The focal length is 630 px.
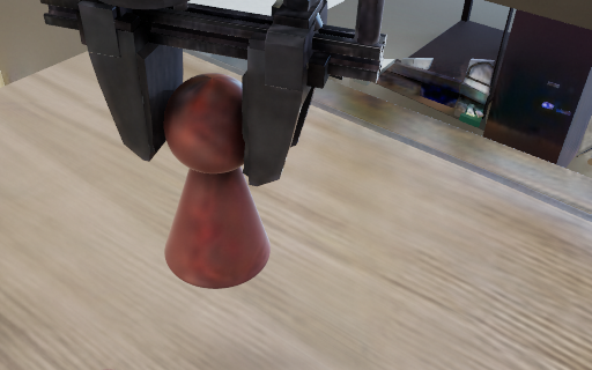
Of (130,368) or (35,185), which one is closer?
(130,368)

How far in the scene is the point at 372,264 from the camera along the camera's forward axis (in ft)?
1.091

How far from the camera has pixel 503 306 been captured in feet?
1.024

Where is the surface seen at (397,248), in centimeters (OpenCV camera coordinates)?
(5.5, 3.4, 34.3)

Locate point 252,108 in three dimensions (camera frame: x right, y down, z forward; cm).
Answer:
(-1.2, -2.1, 17.5)

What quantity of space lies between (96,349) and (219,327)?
5.6 centimetres

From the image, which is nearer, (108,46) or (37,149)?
(108,46)

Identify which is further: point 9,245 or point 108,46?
point 9,245

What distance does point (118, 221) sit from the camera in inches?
13.83

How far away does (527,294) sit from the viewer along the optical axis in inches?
12.59

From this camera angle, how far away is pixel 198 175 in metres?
0.206

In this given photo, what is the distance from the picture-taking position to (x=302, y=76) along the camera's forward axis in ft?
0.538

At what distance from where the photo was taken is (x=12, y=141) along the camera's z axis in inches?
16.08

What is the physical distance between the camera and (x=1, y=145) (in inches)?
15.94

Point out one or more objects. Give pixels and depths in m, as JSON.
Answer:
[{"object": "red cone-shaped pawn", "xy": [205, 109], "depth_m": 0.186}]

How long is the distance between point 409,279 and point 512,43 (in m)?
1.234

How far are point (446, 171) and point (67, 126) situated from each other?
25.4 centimetres

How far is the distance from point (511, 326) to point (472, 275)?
35 mm
